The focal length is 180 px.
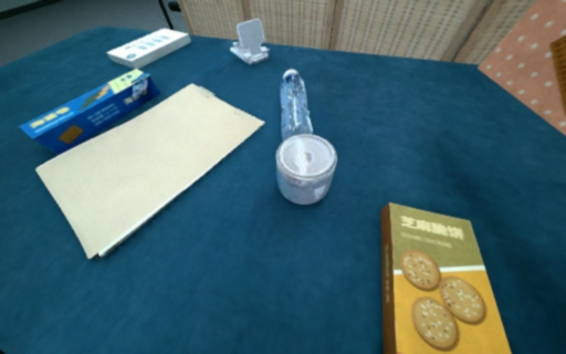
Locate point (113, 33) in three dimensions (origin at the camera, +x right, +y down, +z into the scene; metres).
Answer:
(-0.576, -0.486, 0.623)

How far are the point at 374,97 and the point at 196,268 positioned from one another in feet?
1.39

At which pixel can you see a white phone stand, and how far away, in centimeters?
(255, 54), 46.8 centimeters

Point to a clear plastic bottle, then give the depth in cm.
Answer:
(296, 104), 29.3 cm

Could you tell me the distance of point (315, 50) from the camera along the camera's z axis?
1.657 feet

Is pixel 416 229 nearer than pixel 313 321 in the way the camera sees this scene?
No

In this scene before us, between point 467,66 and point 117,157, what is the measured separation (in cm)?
75.0

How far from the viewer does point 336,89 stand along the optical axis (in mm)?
398

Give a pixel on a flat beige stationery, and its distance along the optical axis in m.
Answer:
(109, 179), 0.275 m

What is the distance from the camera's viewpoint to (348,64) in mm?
455

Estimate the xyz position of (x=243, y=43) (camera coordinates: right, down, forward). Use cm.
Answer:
(-9.7, -33.0, 45.4)

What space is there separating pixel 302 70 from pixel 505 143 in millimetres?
404

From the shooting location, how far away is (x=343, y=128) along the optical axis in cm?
32.7

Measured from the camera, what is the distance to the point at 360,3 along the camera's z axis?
731mm

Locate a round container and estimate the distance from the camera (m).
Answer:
(321,158), 0.211 m

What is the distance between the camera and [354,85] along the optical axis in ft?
1.32

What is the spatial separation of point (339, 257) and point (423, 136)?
257mm

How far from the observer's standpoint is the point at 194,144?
31.2cm

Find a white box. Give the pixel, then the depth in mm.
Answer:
[128,55], 474 mm

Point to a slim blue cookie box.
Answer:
(60, 126)

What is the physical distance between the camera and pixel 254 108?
14.47 inches

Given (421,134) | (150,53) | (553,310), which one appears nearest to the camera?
(553,310)

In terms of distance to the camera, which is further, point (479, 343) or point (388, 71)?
point (388, 71)
